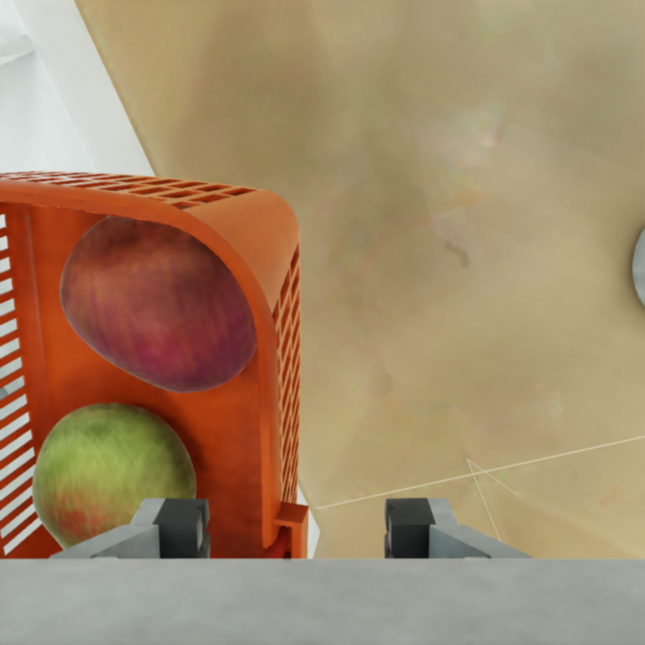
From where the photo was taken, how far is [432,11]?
0.614m

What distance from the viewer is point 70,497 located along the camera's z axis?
298mm

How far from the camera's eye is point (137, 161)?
0.695 m

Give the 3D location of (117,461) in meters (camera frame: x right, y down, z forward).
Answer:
(-0.080, 0.054, 0.301)

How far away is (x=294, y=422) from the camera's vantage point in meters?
0.307

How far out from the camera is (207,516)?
7.07 inches

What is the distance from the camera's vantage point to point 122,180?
27.8 cm

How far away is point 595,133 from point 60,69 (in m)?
0.434

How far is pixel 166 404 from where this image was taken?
0.343 metres

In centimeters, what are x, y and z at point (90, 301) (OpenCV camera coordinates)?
(-7.6, -0.7, 25.5)

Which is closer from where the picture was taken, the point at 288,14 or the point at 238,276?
the point at 238,276

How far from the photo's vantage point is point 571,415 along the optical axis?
29.33 inches

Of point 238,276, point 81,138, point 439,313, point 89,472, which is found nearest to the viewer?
point 238,276

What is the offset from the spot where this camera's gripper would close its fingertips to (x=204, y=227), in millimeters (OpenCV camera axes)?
(-24, -72, 10)

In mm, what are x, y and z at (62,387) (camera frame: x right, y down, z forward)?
(-119, 30, 355)

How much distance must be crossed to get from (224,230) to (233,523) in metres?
0.194

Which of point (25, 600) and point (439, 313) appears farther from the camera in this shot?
point (439, 313)

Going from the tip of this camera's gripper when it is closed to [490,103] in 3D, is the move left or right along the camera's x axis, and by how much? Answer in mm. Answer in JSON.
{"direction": "right", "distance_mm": 144}

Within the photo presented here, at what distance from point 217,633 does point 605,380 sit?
0.674 m

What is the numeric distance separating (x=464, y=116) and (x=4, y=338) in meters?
0.442

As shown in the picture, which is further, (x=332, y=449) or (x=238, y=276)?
(x=332, y=449)

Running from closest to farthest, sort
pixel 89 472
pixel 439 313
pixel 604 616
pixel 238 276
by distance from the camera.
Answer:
pixel 604 616 < pixel 238 276 < pixel 89 472 < pixel 439 313

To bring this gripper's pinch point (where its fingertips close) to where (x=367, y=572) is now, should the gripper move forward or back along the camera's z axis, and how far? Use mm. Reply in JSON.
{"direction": "back", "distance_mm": 60}

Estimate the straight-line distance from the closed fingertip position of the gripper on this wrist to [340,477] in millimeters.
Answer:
655

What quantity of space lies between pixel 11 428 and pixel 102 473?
1.337ft

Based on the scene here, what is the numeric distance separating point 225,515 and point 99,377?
86 millimetres

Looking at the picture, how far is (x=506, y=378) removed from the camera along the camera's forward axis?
0.741 metres
